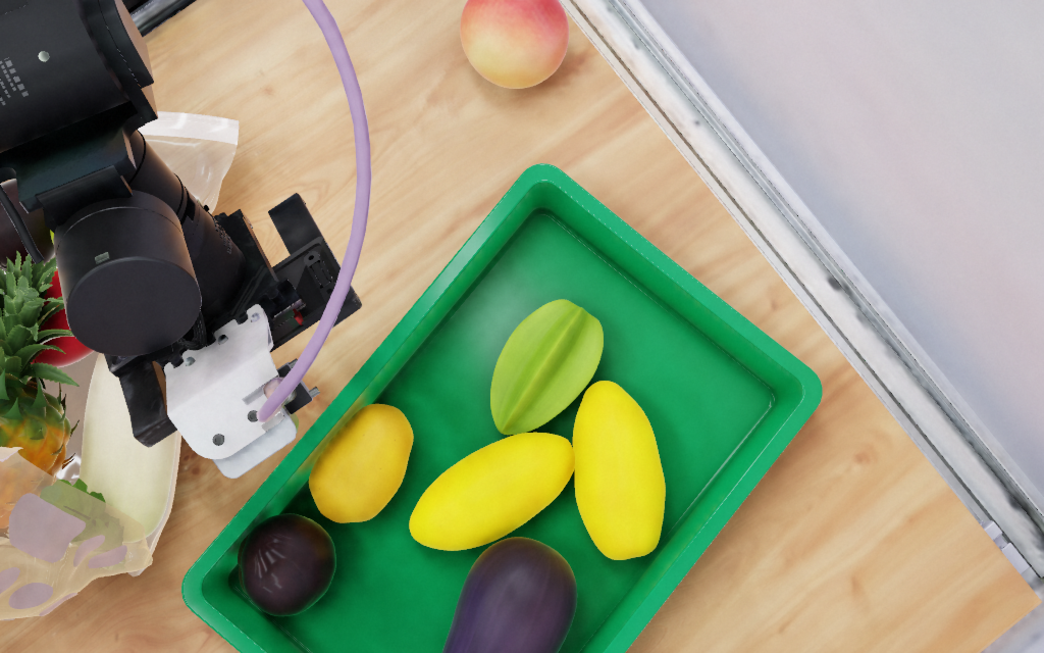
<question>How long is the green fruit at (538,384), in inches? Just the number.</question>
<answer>3.9</answer>
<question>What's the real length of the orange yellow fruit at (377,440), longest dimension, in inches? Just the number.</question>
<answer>3.3</answer>
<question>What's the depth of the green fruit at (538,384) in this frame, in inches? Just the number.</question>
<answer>31.8</answer>
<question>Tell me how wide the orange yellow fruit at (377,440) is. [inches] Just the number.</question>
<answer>2.2</answer>
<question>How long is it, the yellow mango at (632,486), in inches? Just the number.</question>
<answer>4.6</answer>
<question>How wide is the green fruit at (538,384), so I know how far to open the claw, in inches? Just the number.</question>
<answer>2.3</answer>
